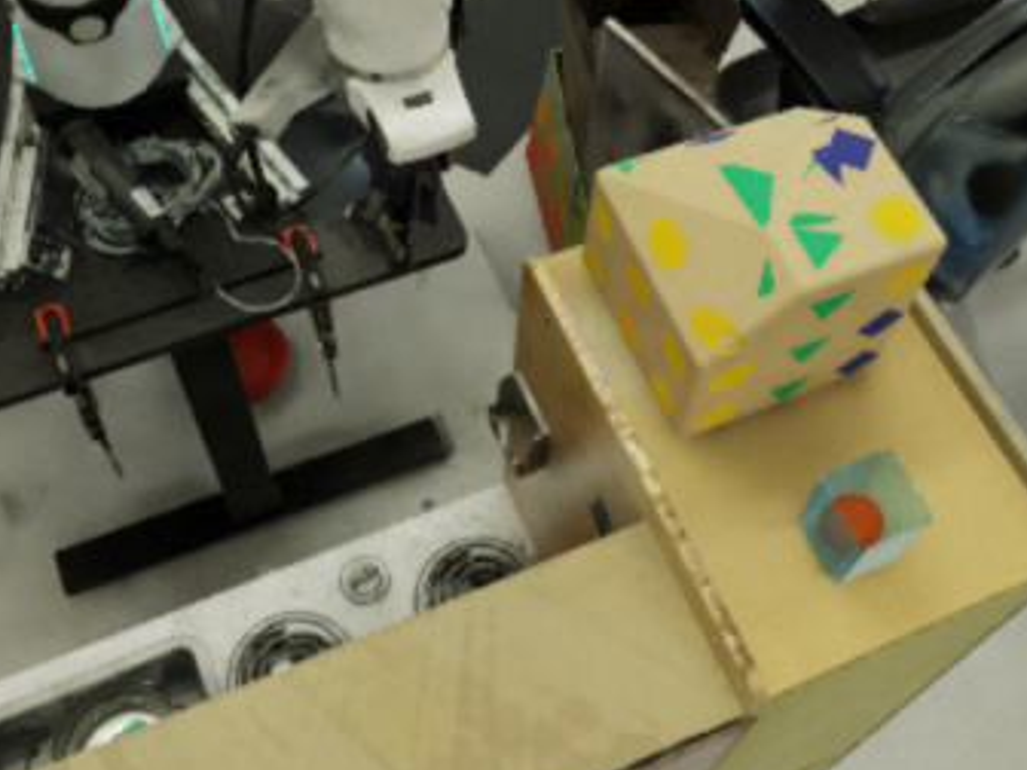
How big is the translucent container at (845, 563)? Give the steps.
Actual span ≈ 8.7 cm
Opposite edges: (810, 544), (913, 485)
Span in the image = √((913 - 810)² + (544 - 485)²) = 119 px
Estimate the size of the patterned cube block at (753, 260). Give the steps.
Actual span ≈ 24.4 cm
Opposite edges: (611, 315), (919, 197)
Span in the image = √((919 - 611)² + (315 - 197)²) = 330 px
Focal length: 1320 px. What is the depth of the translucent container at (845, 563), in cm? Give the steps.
Distance from the camera = focal length × actual span / span in the image = 1320 × 8.7 / 119 = 96.5 cm
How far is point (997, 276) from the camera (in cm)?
228.6
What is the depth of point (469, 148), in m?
2.378
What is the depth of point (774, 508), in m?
0.966
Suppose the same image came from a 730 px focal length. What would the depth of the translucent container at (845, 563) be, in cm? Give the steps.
Distance from the camera = focal length × actual span / span in the image = 730 × 8.7 / 119 = 53.4 cm
